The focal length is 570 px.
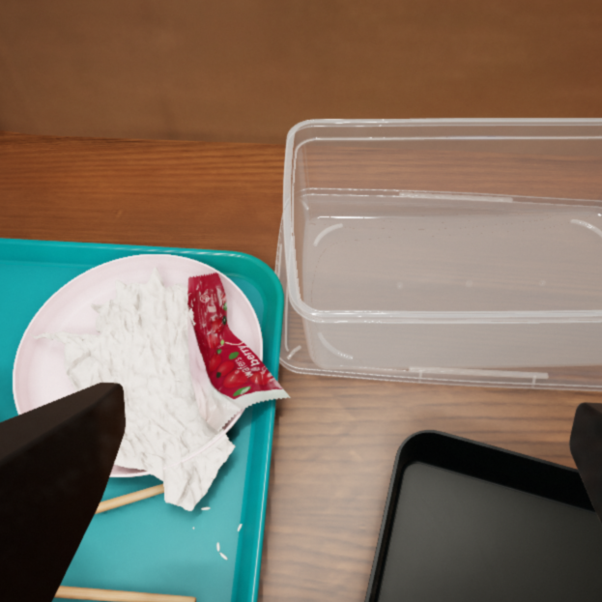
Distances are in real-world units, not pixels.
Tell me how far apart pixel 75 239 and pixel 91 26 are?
183mm

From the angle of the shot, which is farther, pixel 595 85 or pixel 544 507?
pixel 595 85

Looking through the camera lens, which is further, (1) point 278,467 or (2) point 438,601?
(1) point 278,467

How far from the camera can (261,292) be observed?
0.487m

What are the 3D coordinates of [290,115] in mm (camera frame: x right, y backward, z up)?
(-10, -561, 181)

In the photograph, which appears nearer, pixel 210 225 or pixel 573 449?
pixel 573 449

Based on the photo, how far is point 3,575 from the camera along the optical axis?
0.073 metres

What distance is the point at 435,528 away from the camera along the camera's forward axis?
390mm

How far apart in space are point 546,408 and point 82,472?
418mm

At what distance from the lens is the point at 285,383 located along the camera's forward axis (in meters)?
0.450

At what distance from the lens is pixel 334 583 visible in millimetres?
374

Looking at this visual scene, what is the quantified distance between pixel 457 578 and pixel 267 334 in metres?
0.219

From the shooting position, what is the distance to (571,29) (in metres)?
0.474

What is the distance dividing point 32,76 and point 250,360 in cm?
35.1

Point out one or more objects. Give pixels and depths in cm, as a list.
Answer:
- crumpled white paper tissue (142, 354): 42.7 cm
- clear plastic bin (411, 276): 49.3 cm
- red plastic wrapper (218, 351): 43.8 cm
- wooden chopstick (190, 601): 35.7 cm

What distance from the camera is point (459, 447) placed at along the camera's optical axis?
1.272 ft

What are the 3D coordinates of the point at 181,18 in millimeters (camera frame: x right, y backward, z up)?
(-100, -481, 236)

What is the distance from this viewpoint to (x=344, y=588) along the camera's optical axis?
372mm
